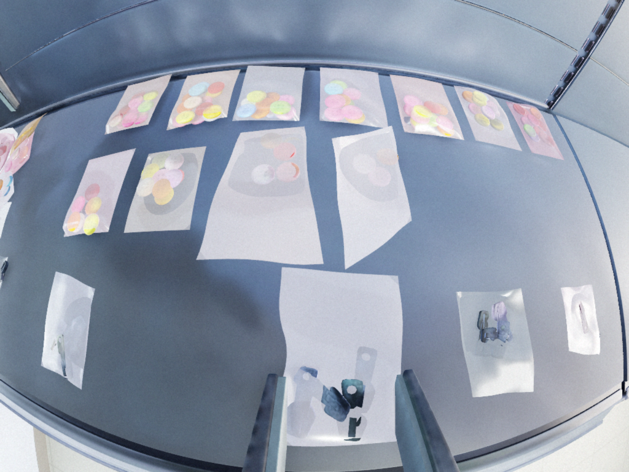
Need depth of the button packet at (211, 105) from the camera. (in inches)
7.3 inches, roughly.

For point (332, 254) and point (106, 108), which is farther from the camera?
Farther: point (106, 108)

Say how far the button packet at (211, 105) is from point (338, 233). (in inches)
Around 5.3 inches, point to point.

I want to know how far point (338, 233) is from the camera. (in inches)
The depth is 6.3 inches.

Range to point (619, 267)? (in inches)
6.0 inches from the camera.

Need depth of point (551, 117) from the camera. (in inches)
Depth: 8.6 inches.

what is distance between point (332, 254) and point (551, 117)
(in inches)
Just about 11.9 inches.

